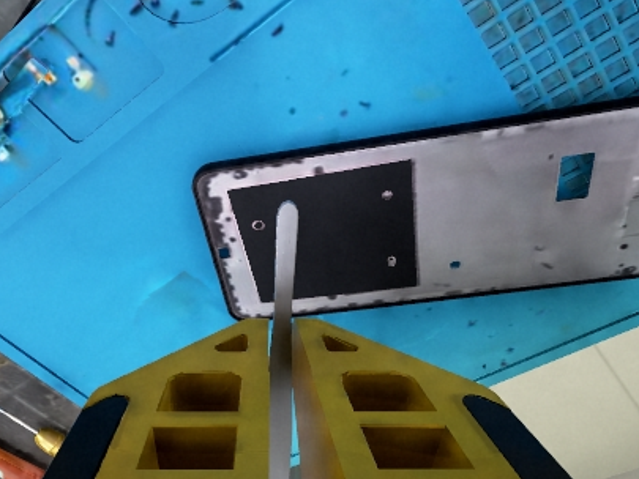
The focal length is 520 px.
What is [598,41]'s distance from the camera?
16.6 centimetres

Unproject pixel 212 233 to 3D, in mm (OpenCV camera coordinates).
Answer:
(-40, -2, 189)

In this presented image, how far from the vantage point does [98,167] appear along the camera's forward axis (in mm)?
176

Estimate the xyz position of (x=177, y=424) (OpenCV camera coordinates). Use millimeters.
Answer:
(-18, 24, 68)

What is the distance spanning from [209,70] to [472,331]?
0.16 meters

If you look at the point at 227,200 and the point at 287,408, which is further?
the point at 227,200

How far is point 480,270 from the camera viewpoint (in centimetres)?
21.0

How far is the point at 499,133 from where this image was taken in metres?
0.17

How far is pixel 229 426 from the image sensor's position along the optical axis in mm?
69

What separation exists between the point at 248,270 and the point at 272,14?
0.10 m

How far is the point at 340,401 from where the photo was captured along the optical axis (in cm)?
7.6

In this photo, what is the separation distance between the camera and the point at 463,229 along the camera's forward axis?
0.647ft

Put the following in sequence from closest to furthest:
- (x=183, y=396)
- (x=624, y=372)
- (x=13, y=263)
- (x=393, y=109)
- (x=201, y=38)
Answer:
1. (x=183, y=396)
2. (x=201, y=38)
3. (x=393, y=109)
4. (x=13, y=263)
5. (x=624, y=372)

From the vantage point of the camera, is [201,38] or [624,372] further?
[624,372]

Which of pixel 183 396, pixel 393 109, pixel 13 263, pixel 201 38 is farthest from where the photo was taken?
pixel 13 263

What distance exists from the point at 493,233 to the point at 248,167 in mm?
92

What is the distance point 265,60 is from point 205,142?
3.5 cm

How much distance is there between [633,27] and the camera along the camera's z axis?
0.542ft

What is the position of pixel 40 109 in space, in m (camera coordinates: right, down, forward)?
(-0.093, -0.043, 0.160)

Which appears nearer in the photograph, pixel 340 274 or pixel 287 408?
pixel 287 408

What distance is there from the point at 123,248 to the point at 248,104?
3.09 inches

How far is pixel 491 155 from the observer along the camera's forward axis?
0.18 metres

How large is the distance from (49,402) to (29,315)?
0.209 ft
